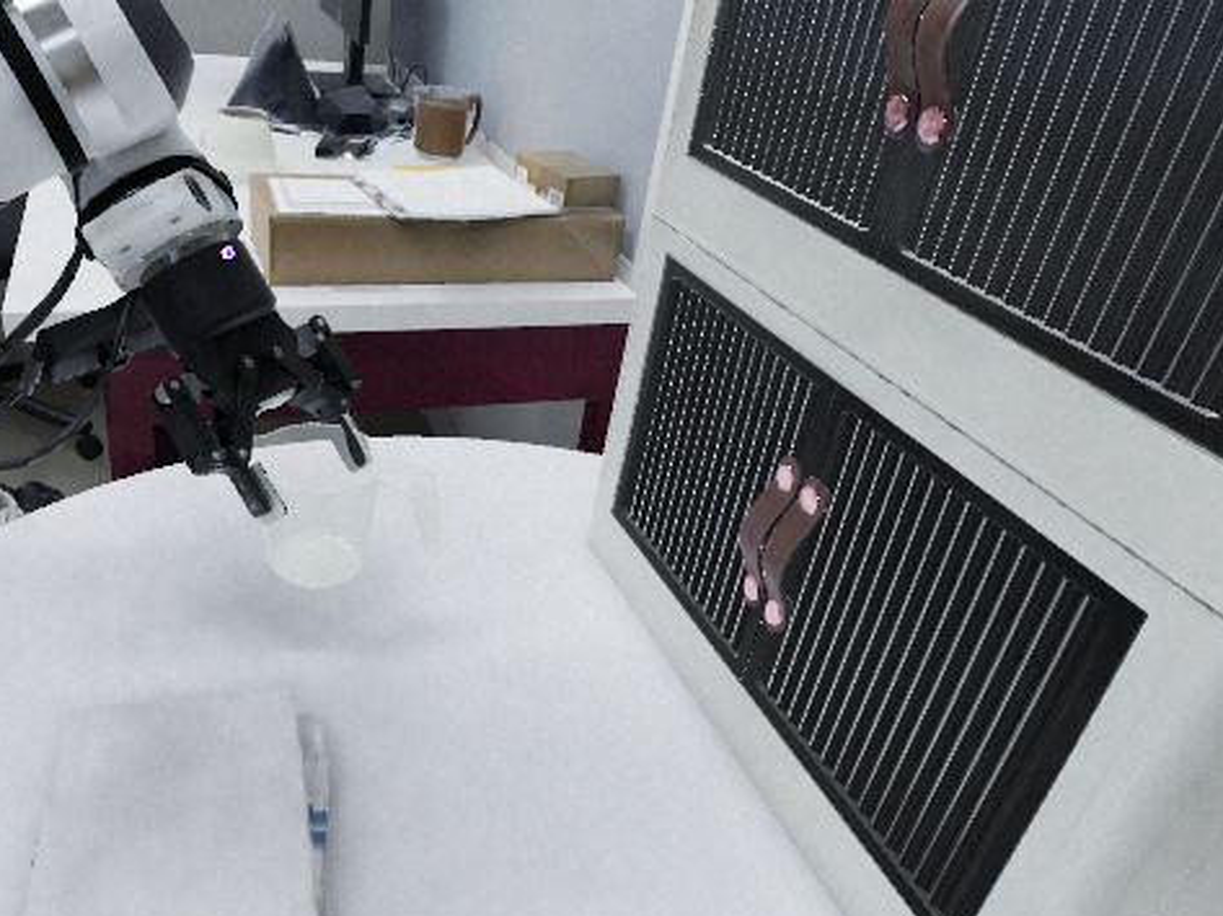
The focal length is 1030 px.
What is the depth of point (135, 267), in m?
0.615
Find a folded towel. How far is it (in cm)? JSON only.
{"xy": [143, 850], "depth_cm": 52.2}
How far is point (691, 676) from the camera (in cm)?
69.1
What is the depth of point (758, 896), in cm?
56.1
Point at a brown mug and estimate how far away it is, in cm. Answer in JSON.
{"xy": [433, 125], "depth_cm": 174.9}
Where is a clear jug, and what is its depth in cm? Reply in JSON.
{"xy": [324, 542], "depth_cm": 64.8}
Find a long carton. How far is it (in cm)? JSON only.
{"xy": [593, 252], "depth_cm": 131.2}
